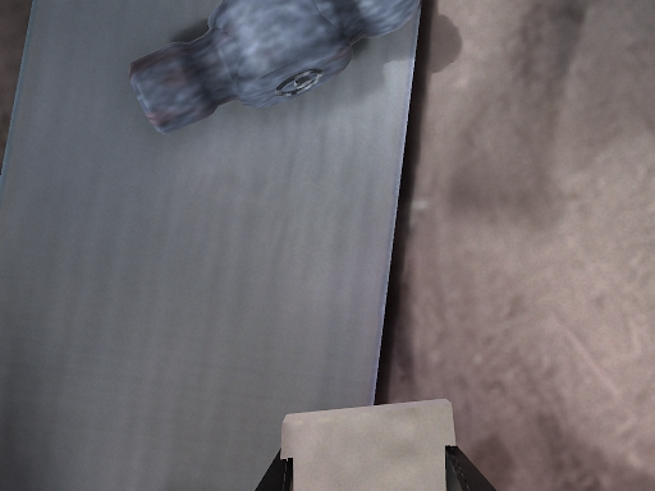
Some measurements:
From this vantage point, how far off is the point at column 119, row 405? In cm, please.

22.5 centimetres

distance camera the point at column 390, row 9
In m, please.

0.214 metres

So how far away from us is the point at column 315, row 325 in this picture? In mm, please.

228 millimetres

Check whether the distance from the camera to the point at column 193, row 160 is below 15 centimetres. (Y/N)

N

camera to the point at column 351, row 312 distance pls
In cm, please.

22.9 centimetres

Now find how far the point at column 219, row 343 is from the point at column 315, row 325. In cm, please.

3.2 centimetres

